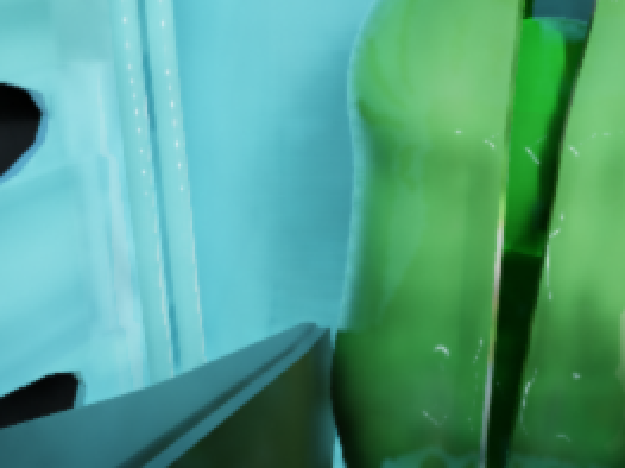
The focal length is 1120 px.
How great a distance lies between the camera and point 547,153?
8.5cm

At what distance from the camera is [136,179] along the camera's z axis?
12.9 centimetres

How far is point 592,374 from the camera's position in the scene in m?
0.085

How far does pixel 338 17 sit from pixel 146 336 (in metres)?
0.044

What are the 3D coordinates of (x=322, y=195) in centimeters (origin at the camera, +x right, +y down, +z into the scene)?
(0.1, -0.4, 12.6)

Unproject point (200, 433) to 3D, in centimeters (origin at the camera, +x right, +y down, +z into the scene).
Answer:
(-0.5, 1.0, 5.5)

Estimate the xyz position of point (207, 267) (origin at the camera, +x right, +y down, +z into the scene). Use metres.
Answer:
(-0.012, 0.004, 0.131)

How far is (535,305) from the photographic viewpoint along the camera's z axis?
8.5 cm

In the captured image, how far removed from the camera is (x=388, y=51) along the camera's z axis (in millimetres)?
84

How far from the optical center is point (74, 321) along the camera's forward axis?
0.130 metres

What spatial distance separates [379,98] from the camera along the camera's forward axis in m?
0.083

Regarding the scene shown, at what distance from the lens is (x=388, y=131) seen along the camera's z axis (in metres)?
0.083

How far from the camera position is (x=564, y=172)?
3.21 inches
